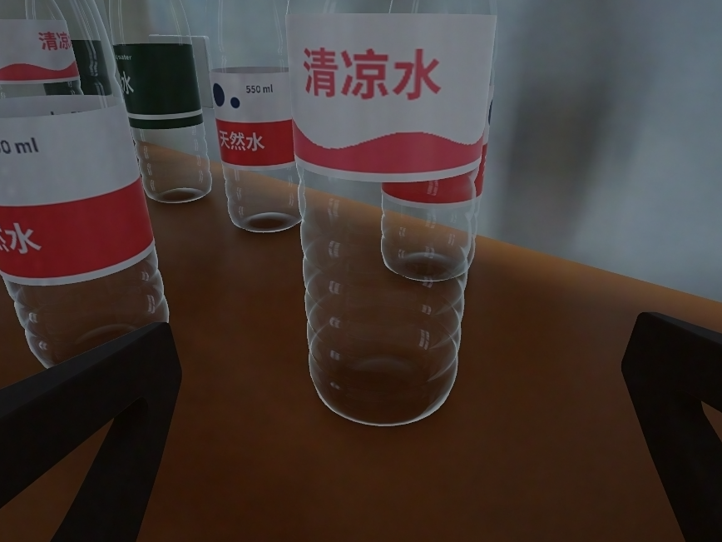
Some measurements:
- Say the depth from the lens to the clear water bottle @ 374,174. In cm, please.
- 14.6 cm
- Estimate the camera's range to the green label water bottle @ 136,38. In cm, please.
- 38.5 cm
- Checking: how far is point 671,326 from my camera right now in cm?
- 8.0 cm
